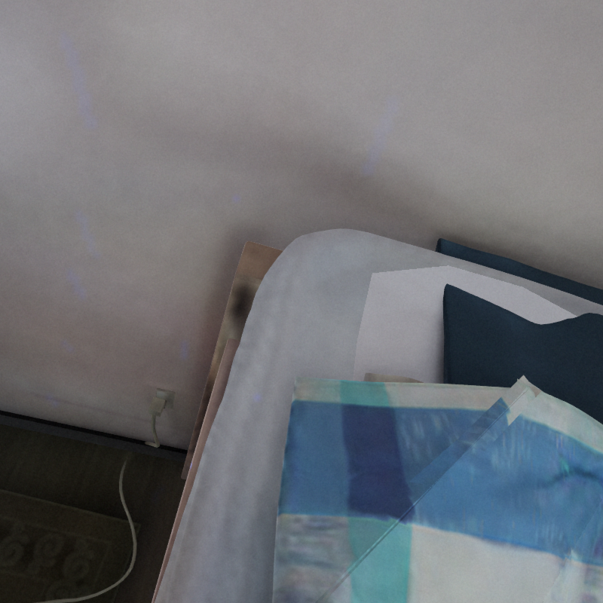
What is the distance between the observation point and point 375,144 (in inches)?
14.55

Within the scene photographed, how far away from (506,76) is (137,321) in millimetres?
556

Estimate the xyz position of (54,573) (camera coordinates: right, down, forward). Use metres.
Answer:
(-0.630, 0.694, 0.977)

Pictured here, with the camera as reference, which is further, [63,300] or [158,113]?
[63,300]

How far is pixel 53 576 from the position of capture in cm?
97.3

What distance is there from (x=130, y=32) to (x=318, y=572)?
373 mm

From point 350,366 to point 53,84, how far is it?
1.131 ft

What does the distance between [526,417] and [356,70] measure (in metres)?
0.271

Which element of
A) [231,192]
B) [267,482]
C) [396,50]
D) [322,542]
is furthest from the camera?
[231,192]

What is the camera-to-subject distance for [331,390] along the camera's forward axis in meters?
0.204

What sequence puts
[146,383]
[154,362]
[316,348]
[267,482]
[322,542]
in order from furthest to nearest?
[146,383]
[154,362]
[316,348]
[267,482]
[322,542]

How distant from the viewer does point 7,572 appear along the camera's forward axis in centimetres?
95.0

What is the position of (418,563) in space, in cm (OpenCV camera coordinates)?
(4.2, 9.5, 14.5)

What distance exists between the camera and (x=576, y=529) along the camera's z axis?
189 millimetres

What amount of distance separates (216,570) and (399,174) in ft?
1.129

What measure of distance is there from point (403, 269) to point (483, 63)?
6.23 inches

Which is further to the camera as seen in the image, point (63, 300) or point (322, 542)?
point (63, 300)

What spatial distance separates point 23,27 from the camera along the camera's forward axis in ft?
1.055

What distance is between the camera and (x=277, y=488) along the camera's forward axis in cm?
22.5

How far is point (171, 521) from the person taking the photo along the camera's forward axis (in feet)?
3.700

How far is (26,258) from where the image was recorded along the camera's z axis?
0.544 meters

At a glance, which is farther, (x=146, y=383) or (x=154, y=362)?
(x=146, y=383)

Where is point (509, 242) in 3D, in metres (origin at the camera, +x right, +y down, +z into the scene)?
(0.215, -0.060, 0.440)
